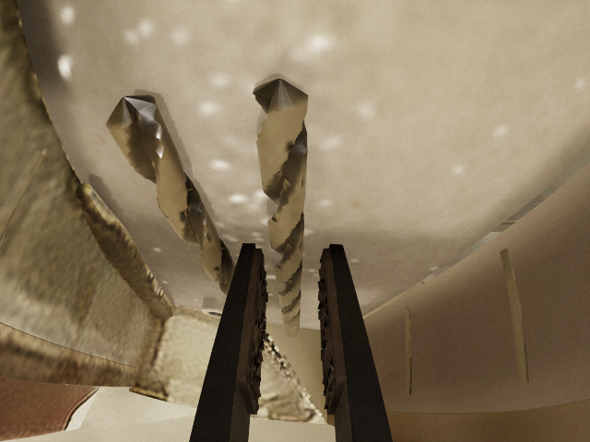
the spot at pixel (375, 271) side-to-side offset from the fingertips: Right 3.1 cm.
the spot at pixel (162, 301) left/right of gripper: Left.
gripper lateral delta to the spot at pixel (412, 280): Right 4.8 cm.
